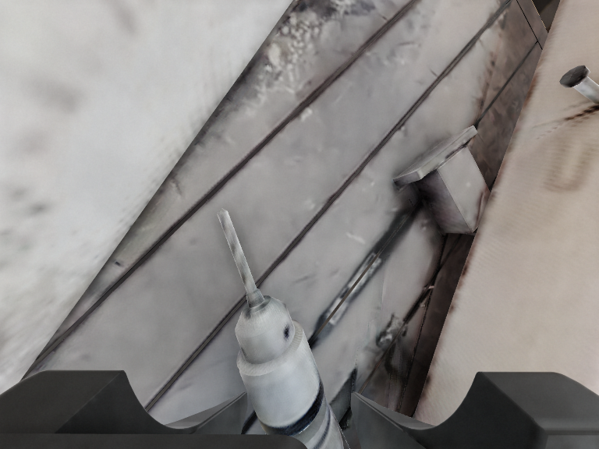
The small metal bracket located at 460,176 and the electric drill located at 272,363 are 8.1 inches apart.
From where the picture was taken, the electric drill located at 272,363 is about 3.7 inches away.
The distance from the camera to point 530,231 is 5.2 inches.
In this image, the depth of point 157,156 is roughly 4.2 inches.
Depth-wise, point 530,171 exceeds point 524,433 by 4.4 inches.
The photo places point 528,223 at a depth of 5.3 inches.
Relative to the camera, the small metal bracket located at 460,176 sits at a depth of 6.4 inches.
